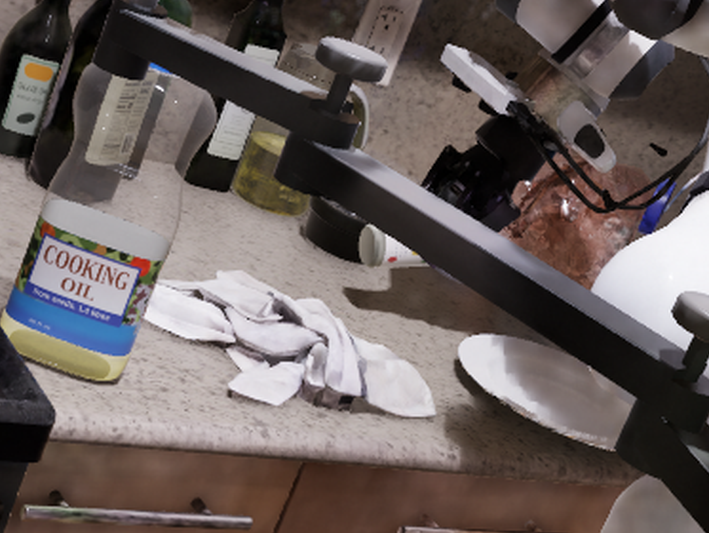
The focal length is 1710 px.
Camera-to-pixel (624, 92) range? Report lengths in metres.
around 1.57 m

Camera-to-oil bottle at (132, 204) range? Report lengths in metres.
around 1.28 m

Camera-to-pixel (666, 320) range? Report lengths in metres.
around 0.93 m

Camera-to-pixel (94, 294) range? Report lengths in metres.
around 1.30 m

Camera-to-pixel (394, 132) range? Report lengths in metres.
around 2.06 m

Camera-to-pixel (643, 347) range? Report lengths in metres.
around 0.61 m

Need depth of pixel (421, 90) from the camera. Report lengths in metres.
around 2.05 m

